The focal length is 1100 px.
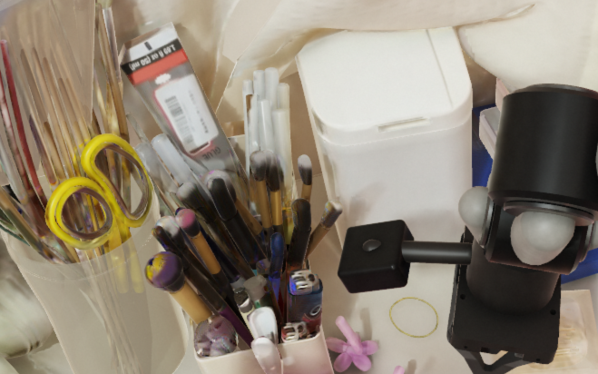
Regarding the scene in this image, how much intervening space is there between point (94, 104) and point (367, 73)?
0.669 feet

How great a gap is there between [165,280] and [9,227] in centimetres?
10.9

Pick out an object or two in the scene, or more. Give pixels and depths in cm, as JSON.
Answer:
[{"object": "yellow scissors", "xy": [97, 186], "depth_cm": 73.7}, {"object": "makeup brushes", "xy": [249, 234], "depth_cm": 79.8}]

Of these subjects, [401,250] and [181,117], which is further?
[181,117]

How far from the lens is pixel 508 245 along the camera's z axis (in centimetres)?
58.6

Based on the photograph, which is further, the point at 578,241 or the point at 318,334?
the point at 318,334

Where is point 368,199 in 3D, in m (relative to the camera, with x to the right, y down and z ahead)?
(0.054, 0.010, 0.856)

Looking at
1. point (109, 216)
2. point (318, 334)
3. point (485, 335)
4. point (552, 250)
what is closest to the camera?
point (552, 250)

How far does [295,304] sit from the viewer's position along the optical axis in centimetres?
77.3

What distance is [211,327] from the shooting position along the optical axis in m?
0.789

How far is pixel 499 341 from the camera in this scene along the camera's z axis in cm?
66.8

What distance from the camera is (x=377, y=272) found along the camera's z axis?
0.687 m

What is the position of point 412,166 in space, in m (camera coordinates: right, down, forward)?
(0.087, -0.016, 0.837)

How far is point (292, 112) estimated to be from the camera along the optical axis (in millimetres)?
942

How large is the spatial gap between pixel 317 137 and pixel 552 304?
24.0 centimetres

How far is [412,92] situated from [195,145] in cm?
16.4

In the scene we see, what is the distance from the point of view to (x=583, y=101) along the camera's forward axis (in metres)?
0.528

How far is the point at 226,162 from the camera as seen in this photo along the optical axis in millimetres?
818
